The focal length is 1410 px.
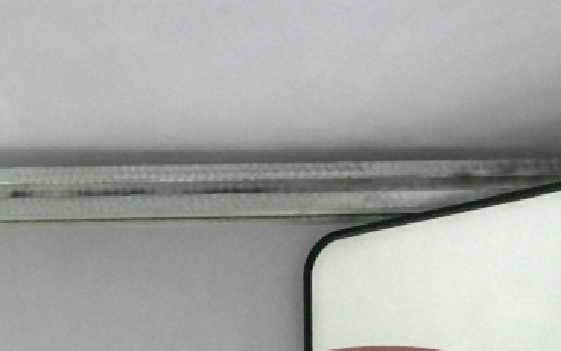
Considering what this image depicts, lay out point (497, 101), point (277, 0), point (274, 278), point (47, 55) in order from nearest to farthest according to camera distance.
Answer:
point (277, 0), point (47, 55), point (497, 101), point (274, 278)

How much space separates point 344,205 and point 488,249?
0.300ft

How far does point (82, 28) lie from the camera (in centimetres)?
68.4

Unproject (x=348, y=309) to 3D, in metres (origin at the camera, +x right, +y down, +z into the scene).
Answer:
(0.038, 0.075, 0.783)

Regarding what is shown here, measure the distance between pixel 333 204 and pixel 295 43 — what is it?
12.6 centimetres

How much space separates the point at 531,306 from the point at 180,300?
0.21 meters

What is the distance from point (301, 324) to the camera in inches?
31.67

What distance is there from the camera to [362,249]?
789 millimetres

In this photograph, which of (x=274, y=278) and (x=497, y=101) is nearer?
(x=497, y=101)

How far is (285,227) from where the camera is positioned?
0.82 meters

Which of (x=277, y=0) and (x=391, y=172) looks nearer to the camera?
(x=277, y=0)

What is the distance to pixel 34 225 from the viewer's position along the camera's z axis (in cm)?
81.5

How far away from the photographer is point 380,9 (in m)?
0.67

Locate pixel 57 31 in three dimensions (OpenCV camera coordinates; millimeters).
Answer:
(-107, -69, 687)

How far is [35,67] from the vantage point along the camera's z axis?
2.371ft

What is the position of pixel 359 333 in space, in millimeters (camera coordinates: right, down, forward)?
(44, 87, 774)

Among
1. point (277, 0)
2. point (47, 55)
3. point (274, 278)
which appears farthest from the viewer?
point (274, 278)

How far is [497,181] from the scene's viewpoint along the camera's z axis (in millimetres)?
802

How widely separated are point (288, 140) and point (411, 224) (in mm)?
88

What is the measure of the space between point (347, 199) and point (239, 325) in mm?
96

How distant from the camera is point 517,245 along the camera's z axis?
73.3cm

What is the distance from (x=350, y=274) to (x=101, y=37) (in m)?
0.20

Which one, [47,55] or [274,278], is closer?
[47,55]
